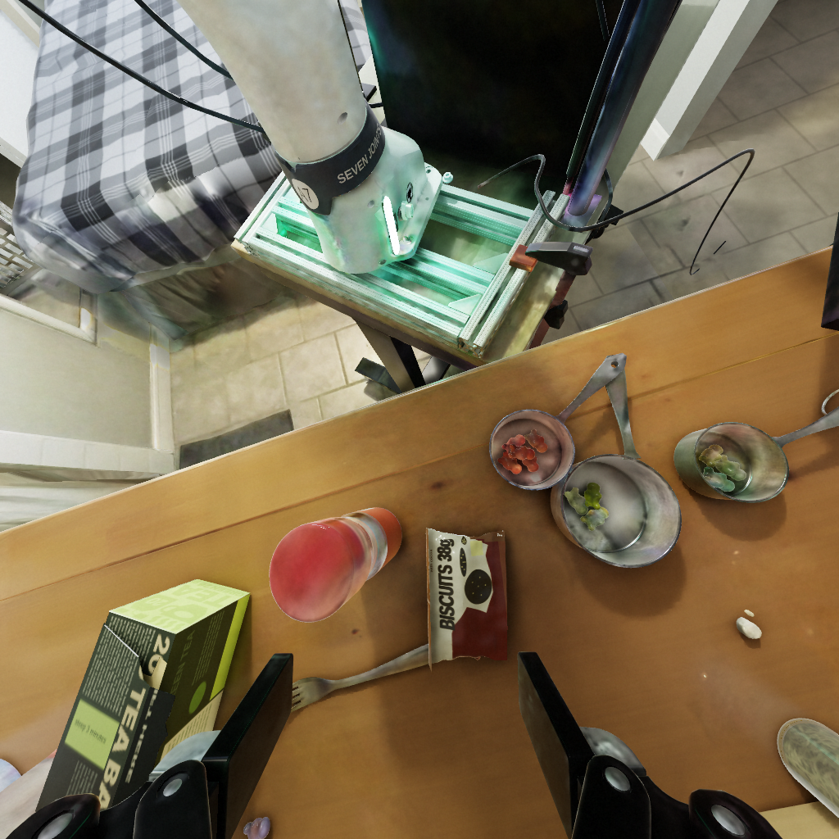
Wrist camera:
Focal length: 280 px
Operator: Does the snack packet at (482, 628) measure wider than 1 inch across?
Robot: Yes.
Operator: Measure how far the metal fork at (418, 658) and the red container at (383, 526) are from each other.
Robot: About 5.0 inches.
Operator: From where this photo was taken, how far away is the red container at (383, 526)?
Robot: About 9.2 inches.
